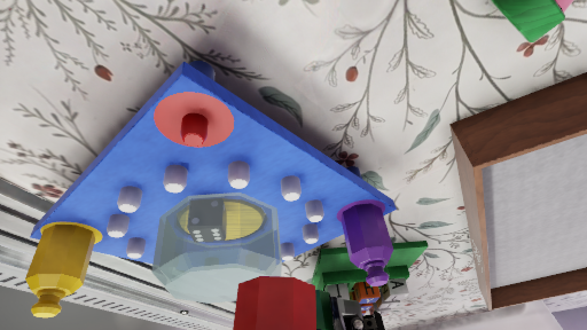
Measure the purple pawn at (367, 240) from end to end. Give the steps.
Actual span: about 4.2 cm
Endpoints: (359, 204), (379, 285)
Span in pixels = sqrt((379 - 359)^2 + (285 - 204)^2) = 83 px
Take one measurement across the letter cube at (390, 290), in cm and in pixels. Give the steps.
Actual span: about 2.6 cm
Endpoints: (381, 293), (406, 287)
Span in pixels = sqrt((406 - 381)^2 + (293 - 287)^2) = 26 px
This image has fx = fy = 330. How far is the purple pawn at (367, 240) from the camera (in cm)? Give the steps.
Distance from the camera = focal length * actual span / span in pixels = 330 * 4.2 / 83 = 16.7 cm
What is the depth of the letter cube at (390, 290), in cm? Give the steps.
Distance from the camera = focal length * actual span / span in pixels = 330 * 2.6 / 26 = 33.0 cm
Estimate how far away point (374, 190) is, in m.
0.180
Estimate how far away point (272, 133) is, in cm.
13.0
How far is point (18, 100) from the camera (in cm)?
14.1
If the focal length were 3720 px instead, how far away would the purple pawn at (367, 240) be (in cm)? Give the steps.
Distance from the camera = focal length * actual span / span in pixels = 3720 * 4.2 / 83 = 188.2 cm
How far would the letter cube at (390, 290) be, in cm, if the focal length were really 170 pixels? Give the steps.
Distance from the camera = focal length * actual span / span in pixels = 170 * 2.6 / 26 = 17.0 cm
